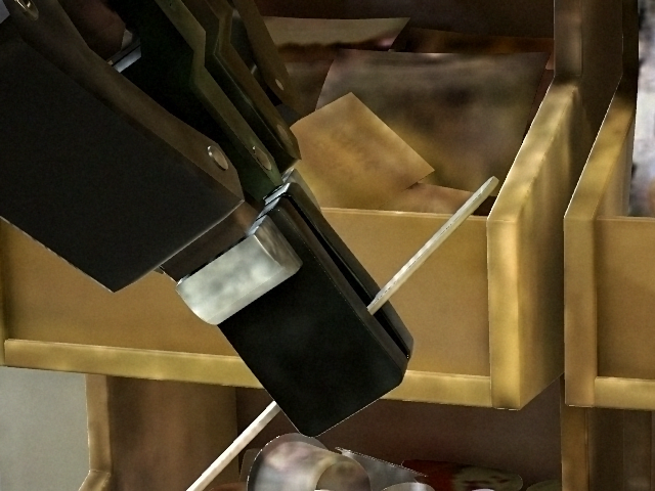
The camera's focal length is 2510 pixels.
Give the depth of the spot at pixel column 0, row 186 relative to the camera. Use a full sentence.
In this image, the depth of the spot at pixel column 0, row 186 is roughly 37.8 centimetres.

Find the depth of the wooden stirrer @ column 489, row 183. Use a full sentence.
Relative to the camera, the wooden stirrer @ column 489, row 183 sits at a depth of 41.9 centimetres.

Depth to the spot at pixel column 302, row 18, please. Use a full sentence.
In camera coordinates, the spot at pixel column 302, row 18 has a depth of 81.7 centimetres.

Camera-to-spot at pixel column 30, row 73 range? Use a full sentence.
Relative to the camera, the spot at pixel column 30, row 73 sits at a depth of 36.3 centimetres.

